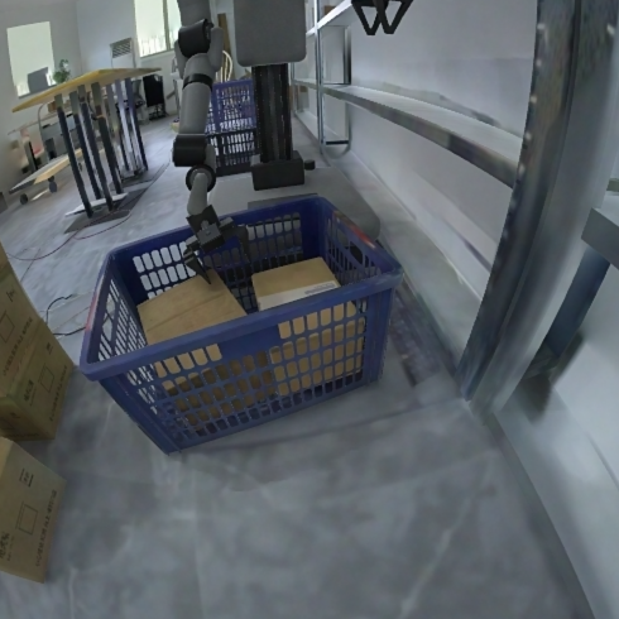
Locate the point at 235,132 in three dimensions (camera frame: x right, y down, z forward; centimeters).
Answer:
(-41.2, -94.1, 154.9)

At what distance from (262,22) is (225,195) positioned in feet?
1.714

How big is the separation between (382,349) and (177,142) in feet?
1.740

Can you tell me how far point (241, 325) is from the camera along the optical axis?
15.97 inches

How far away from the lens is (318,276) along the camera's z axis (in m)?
0.665

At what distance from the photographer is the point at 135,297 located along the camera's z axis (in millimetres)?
669

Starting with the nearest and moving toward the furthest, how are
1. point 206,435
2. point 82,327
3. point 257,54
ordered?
point 206,435 < point 257,54 < point 82,327

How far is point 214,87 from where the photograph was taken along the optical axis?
1.371 metres

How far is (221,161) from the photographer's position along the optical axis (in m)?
1.654

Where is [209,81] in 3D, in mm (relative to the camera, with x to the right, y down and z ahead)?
(-213, -453, 528)

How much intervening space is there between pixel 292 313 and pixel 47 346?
2.147ft

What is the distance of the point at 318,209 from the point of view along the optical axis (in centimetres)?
70.3

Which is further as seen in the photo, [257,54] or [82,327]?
[82,327]

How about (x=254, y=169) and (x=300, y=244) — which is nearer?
(x=300, y=244)

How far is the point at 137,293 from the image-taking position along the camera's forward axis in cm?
66.5

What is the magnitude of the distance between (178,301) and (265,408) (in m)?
0.267

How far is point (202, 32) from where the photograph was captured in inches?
18.50
